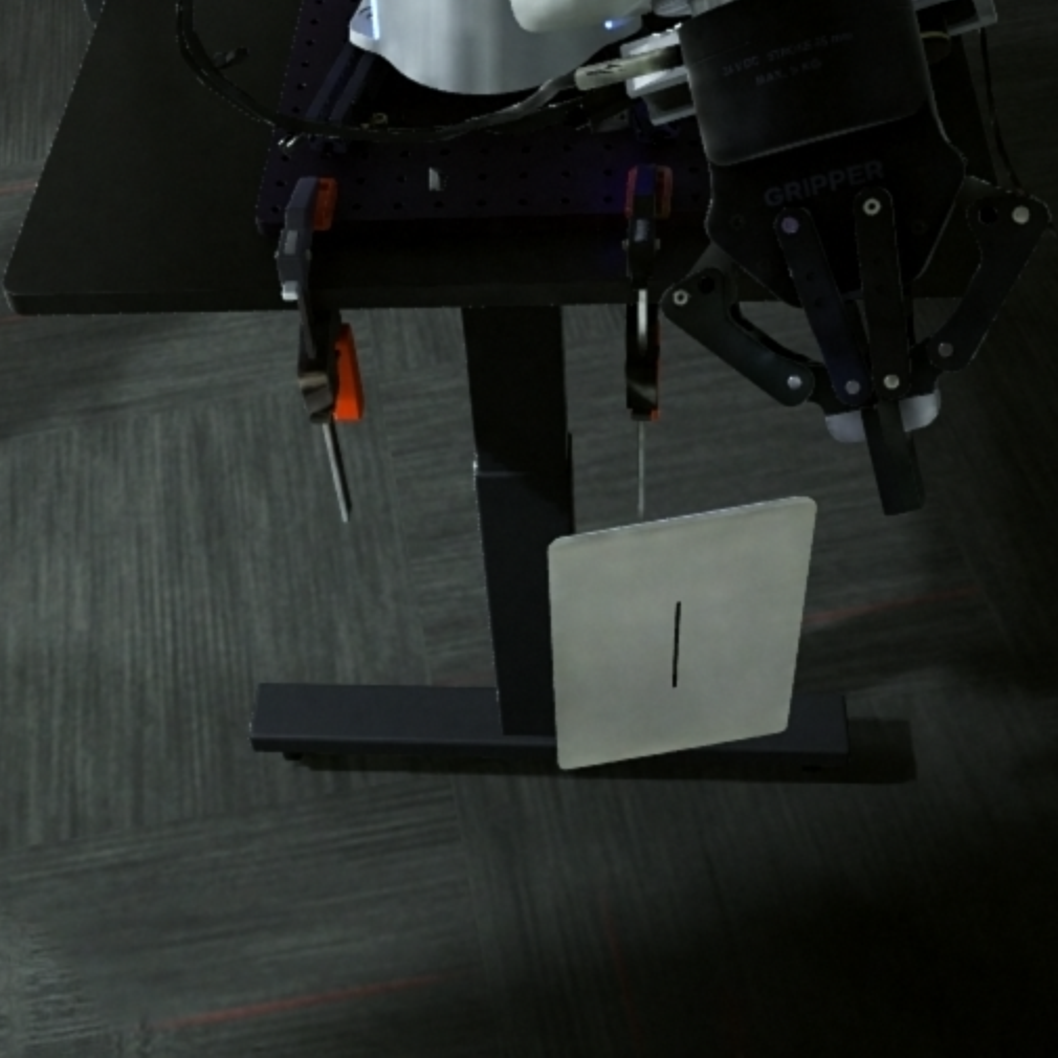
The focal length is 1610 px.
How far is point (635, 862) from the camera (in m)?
1.612
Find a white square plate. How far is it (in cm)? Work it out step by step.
Pixel: (675, 671)
Endpoints: (553, 655), (802, 611)
Apparent size = √((802 - 553)² + (655 - 611)²) = 253 px
Physical size ≈ 7.7 cm
Depth = focal length × physical size / apparent size = 1610 × 7.7 / 253 = 49.0 cm
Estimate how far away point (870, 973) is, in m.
1.506
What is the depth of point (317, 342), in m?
0.983
